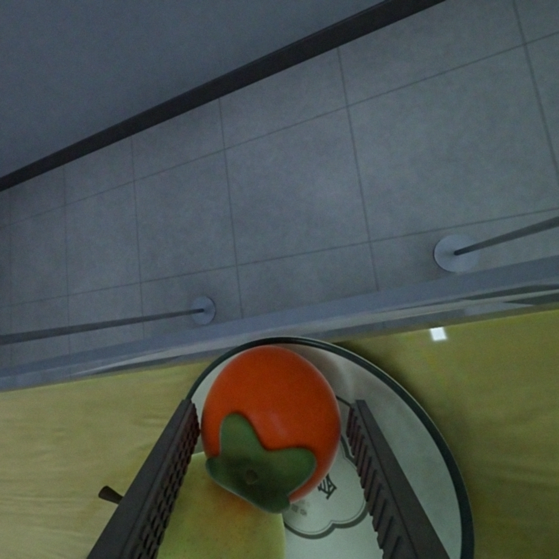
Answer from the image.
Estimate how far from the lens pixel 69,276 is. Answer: 130.4 cm
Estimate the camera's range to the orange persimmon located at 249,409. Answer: 8.5 cm
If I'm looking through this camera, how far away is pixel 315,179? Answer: 89.9 cm
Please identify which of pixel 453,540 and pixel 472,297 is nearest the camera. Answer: Pixel 453,540
